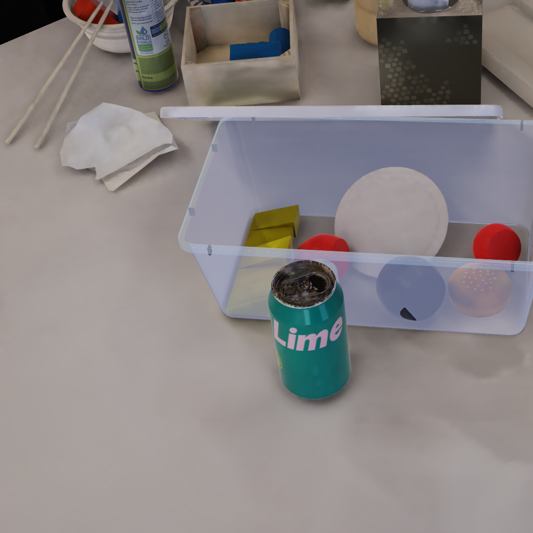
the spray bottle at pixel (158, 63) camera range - 1.3 metres.
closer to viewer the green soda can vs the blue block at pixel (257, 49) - The green soda can.
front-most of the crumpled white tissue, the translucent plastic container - The translucent plastic container.
